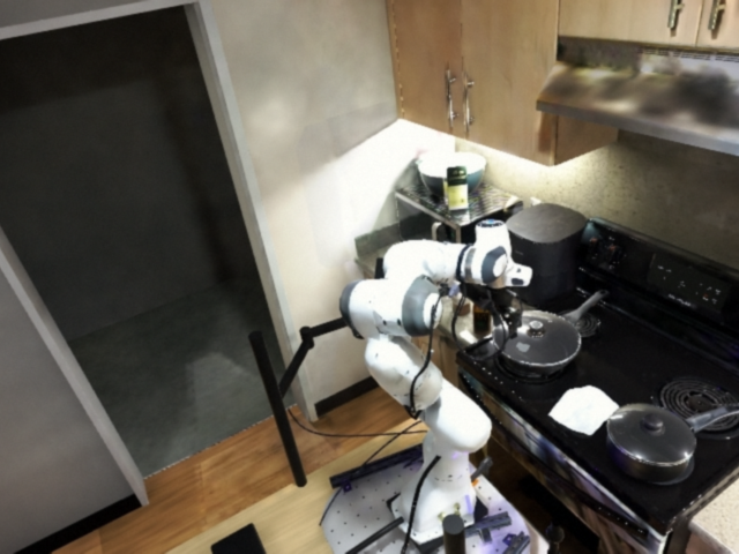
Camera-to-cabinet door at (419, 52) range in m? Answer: The depth of the cabinet door at (419, 52) is 2.01 m.
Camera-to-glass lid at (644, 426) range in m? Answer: The depth of the glass lid at (644, 426) is 1.31 m.
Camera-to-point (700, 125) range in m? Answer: The depth of point (700, 125) is 1.10 m.
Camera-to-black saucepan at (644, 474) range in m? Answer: The depth of the black saucepan at (644, 474) is 1.29 m.
